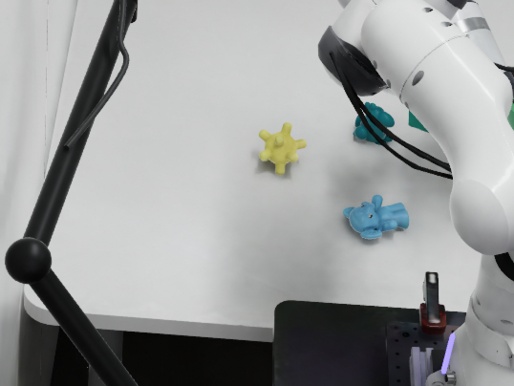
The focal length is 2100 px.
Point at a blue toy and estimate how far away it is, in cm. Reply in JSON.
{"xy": [374, 220], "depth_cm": 308.5}
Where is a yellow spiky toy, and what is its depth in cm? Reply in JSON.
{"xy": [279, 143], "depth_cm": 314.9}
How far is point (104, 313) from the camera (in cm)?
291.1
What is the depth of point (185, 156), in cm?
319.7
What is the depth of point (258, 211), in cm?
311.7
